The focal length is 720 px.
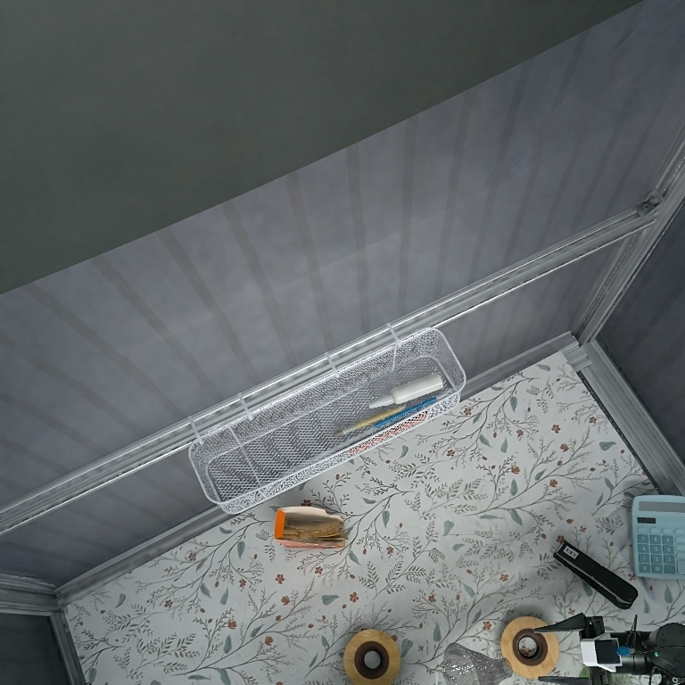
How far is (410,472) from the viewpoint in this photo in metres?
1.41

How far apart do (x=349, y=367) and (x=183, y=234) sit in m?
0.47

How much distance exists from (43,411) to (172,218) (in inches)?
66.97

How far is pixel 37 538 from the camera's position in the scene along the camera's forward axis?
114.4 cm

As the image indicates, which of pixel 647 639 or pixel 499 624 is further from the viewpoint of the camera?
pixel 499 624

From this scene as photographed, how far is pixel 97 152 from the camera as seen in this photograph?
2004mm

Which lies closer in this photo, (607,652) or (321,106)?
(607,652)

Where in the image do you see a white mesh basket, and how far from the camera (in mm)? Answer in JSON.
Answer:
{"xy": [367, 449], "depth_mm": 1071}

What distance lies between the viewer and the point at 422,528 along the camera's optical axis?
4.472ft

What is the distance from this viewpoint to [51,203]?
2087 mm

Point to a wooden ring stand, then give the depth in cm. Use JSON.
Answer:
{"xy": [354, 645], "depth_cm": 127.1}

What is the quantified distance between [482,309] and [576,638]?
24.20 inches

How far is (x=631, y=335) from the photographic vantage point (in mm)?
1374

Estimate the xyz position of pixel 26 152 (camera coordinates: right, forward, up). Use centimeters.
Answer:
(-83.4, 188.9, 50.2)

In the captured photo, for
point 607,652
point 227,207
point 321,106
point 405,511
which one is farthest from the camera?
point 321,106

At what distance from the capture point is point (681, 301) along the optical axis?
1152mm

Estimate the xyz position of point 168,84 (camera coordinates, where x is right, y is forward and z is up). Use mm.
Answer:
(-466, 1913, 690)

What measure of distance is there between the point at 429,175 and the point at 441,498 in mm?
828

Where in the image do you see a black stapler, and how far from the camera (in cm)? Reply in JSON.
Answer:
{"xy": [593, 574], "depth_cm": 125.7}

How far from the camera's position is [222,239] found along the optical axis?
0.63 meters
